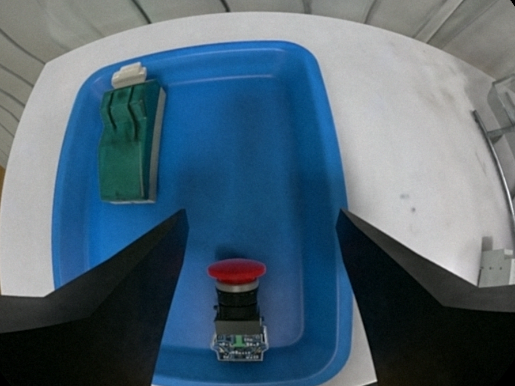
Which way, and how far, should the hand shift sideways to be centered on the spot at pixel 385,61?

Right by 16.2 cm

relative position of the silver mesh rack @ 491,146 wrt fingertips in gripper coords

Right by 34.4 cm, up by 1.9 cm, forward by 11.3 cm

Robot, is the spot at pixel 372,128 under 30 cm from your finger tips?

Yes

Give the along-axis distance from the fingertip plane to the spot at pixel 385,61.

18.8 cm

sideways + vertical offset from gripper axis to the spot at pixel 216,254

Left by 3.2 cm, down by 6.8 cm

